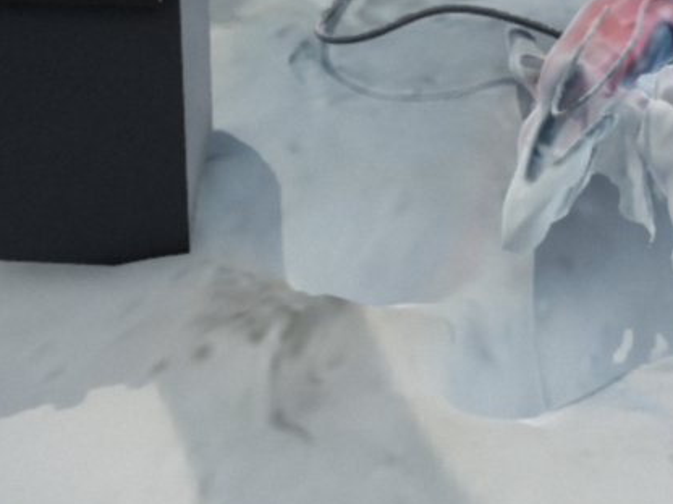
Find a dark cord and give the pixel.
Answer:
(327, 15)

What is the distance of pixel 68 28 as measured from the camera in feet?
4.733

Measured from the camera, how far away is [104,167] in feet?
4.947

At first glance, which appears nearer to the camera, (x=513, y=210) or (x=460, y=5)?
(x=513, y=210)

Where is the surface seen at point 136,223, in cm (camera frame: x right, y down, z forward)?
(-12.3, -1.7, 153.5)

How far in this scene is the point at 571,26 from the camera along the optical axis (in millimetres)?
1597

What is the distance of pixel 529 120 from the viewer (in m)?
1.575

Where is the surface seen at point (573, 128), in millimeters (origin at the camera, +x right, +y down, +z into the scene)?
(147, -77, 1547)

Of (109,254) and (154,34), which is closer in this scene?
(154,34)

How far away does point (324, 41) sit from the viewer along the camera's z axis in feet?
5.474

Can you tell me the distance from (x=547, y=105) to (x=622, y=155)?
5.7cm

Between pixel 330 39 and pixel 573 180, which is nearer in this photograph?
pixel 573 180

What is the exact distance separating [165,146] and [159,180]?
27 mm

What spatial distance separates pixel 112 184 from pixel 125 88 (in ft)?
0.246

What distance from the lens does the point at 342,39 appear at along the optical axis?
1654 millimetres

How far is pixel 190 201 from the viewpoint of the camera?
153.4 cm

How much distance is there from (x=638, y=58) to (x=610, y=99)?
0.178ft

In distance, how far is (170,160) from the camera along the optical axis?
1.501 m
